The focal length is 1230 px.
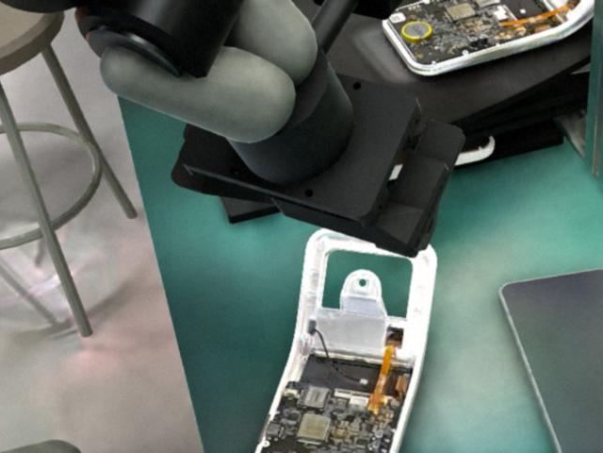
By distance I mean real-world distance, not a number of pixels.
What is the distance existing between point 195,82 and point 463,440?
0.919 ft

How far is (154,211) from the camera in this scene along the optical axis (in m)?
0.84

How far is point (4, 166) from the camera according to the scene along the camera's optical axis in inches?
84.05

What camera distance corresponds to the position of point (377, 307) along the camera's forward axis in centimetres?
70.4

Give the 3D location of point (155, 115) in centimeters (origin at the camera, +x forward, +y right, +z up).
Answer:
(93.4, -11.0, 8.4)

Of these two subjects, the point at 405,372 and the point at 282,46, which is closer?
the point at 282,46

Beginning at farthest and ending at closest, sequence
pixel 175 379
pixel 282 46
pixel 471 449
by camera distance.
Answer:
pixel 175 379, pixel 471 449, pixel 282 46

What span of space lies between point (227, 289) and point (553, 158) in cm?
24.8

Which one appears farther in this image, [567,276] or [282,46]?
[567,276]

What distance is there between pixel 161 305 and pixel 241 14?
1352 millimetres

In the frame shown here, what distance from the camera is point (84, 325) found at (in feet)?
5.84

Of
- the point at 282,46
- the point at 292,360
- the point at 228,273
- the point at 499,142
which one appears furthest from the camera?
the point at 499,142

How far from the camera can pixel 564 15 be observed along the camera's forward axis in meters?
0.82

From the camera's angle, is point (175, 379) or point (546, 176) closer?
point (546, 176)

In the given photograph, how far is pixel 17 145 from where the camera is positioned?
163.2 centimetres

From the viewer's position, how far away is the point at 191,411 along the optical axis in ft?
5.46

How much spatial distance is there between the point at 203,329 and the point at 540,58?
0.938 feet

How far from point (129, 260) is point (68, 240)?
0.394 ft

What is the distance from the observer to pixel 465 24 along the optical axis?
82.4cm

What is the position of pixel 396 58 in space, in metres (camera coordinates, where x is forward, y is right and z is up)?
(0.824, 0.063, 0.113)

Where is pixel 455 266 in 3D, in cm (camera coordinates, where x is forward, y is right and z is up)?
(77.5, 9.7, -2.5)

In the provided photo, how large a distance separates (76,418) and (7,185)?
1.862 ft

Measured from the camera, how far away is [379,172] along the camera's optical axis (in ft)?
1.81
